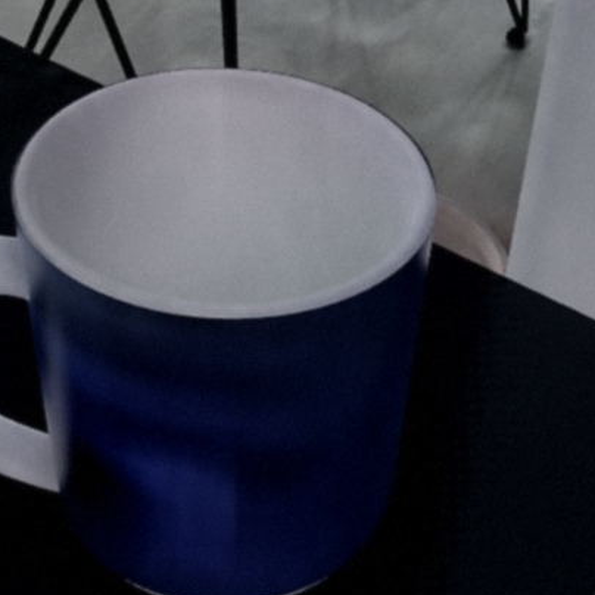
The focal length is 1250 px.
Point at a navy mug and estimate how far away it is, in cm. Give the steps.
Location: (273, 220)
Endpoints: (62, 505), (364, 101)
Apparent span = sqrt((364 - 62)^2 + (505 - 101)^2) = 504 px
Physical span: about 10.4 cm
Depth = focal length * physical span / apparent span = 1250 * 10.4 / 504 = 25.8 cm
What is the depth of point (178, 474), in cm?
23.2
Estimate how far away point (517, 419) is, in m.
0.318
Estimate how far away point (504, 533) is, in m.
0.291
